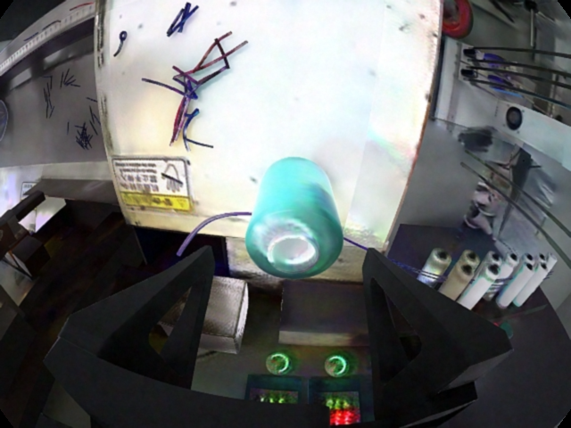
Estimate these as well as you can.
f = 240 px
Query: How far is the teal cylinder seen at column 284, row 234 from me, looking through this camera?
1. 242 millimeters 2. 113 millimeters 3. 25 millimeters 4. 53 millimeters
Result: 2
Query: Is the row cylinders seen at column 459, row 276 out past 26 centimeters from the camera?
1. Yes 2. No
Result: 2
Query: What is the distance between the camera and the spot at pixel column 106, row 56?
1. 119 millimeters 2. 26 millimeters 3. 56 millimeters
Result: 1
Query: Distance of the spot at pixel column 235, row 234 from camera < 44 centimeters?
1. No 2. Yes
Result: 2
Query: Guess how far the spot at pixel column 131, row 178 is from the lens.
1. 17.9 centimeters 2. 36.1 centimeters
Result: 1
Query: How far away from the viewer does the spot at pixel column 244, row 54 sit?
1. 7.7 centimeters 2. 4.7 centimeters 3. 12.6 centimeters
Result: 3
